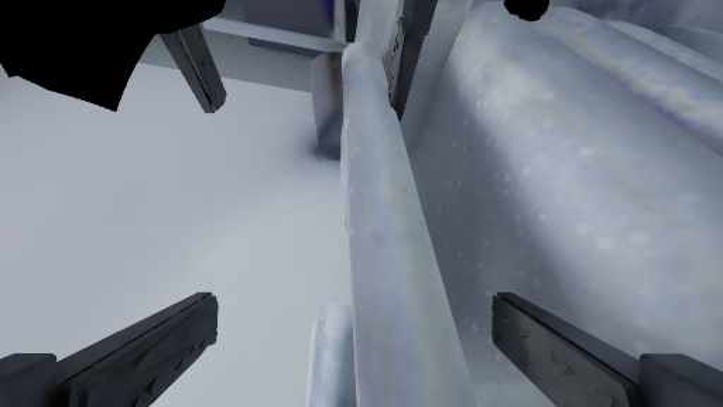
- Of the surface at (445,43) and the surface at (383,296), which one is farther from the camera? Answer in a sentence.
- As for the surface at (383,296) and the surface at (445,43), the farther away is the surface at (445,43).
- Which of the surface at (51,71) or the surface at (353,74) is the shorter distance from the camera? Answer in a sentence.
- The surface at (51,71) and the surface at (353,74) differ in depth, and the closer of them is the surface at (51,71).
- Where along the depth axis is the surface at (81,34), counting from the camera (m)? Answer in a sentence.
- In camera coordinates, the surface at (81,34) has a depth of 0.012 metres.
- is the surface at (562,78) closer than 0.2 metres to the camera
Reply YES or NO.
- YES
